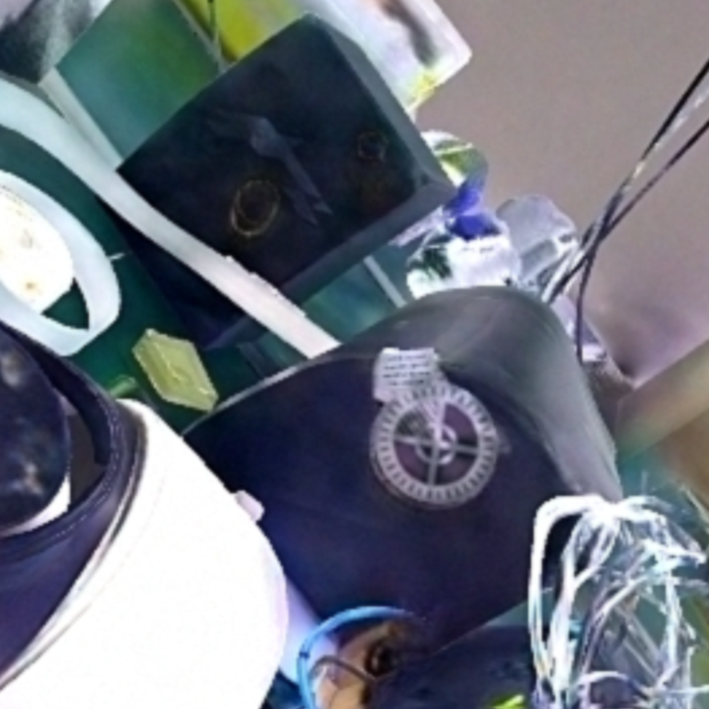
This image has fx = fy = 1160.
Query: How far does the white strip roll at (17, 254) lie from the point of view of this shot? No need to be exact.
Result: About 65 cm
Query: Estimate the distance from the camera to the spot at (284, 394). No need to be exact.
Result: About 65 cm
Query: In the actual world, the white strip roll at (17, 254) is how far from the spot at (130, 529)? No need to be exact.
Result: About 39 cm
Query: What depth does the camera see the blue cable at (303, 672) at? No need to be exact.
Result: About 54 cm
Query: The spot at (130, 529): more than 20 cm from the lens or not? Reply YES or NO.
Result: YES
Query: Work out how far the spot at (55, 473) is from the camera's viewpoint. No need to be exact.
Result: About 30 cm
